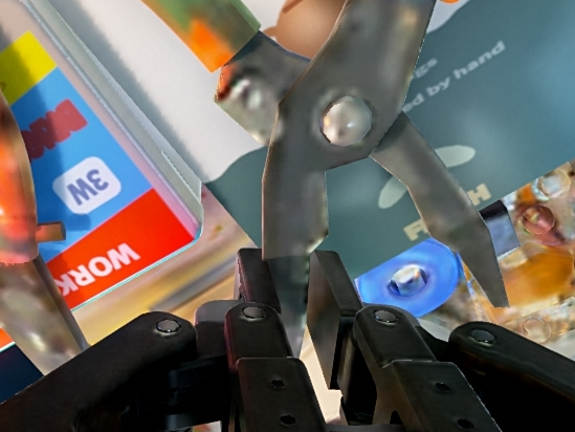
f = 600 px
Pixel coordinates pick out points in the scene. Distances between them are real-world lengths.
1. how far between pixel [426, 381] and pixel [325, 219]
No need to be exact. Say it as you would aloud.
six centimetres
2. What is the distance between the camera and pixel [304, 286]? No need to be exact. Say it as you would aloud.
sixteen centimetres
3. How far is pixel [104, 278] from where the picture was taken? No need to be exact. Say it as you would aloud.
eighteen centimetres
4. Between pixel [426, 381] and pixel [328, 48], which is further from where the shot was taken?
pixel [328, 48]
